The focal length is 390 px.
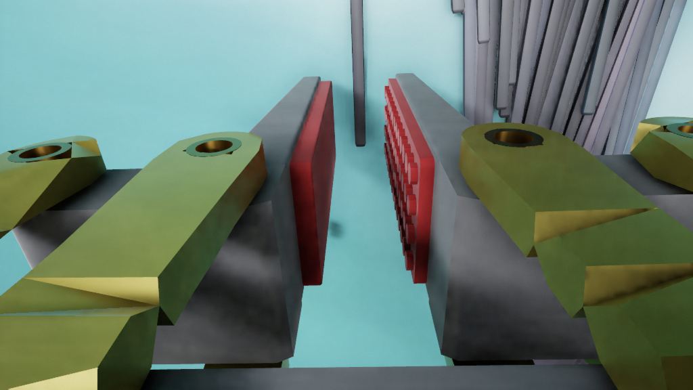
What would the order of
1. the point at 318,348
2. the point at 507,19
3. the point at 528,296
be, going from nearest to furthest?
the point at 528,296 → the point at 507,19 → the point at 318,348

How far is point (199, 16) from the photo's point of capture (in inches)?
4.36

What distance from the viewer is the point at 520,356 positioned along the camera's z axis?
50 mm

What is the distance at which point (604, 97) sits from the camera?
11.6 cm

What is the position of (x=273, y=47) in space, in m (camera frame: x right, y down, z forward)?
(-0.021, -0.043, 0.114)

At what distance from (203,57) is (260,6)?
0.90 inches

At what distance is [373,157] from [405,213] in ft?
0.222

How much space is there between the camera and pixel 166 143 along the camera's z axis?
128mm

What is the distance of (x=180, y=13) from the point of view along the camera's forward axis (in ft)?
0.362

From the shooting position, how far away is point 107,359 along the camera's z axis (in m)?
0.019

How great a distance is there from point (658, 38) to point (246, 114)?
12.0 cm

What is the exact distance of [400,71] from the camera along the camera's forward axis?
117 mm

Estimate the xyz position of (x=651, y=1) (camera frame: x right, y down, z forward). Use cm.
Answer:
(8.0, -5.1, 10.3)

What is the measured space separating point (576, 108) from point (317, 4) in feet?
0.267

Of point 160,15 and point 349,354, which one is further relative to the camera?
point 349,354

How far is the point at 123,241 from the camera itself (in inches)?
1.07

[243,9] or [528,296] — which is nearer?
[528,296]
